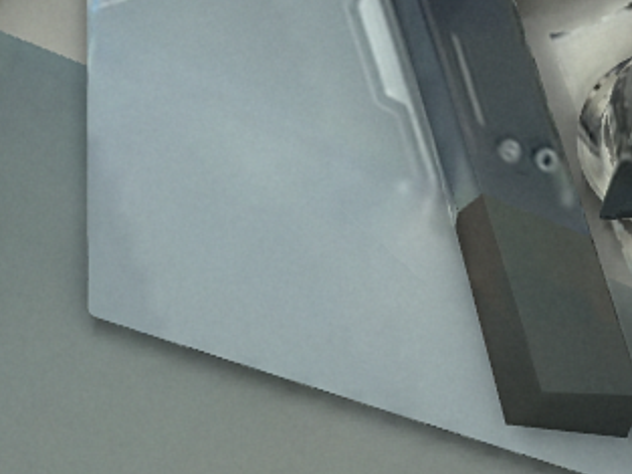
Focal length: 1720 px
How much is the distance from the grey panel near (433, 198) to point (134, 105), in inches? Reply in plain English.
Around 4.9 inches.
How much is the distance from point (291, 61) to point (495, 287), in inches? Reply in plain English.
Around 4.8 inches.
How much is the distance from point (253, 341) to point (101, 85), in inches? Reply in plain English.
Around 4.7 inches.
How much is the distance from point (497, 148) to point (198, 9), in inches? Reply in plain English.
Around 5.2 inches.
what depth is the grey panel near (433, 198) at
In inches, please. Reply in plain English.
Approximately 26.9 inches.
Say the depth of point (291, 61). In inches, please. Reply in plain English.
I'd say 27.1 inches.
Guess how far point (134, 105) is from the lens. In inches, please. Reply in plain English.
Point (134, 105) sits about 27.1 inches away.
Tell me the distance between the camera and point (495, 287). In inches, please. Reply in plain English.
The depth is 26.3 inches.
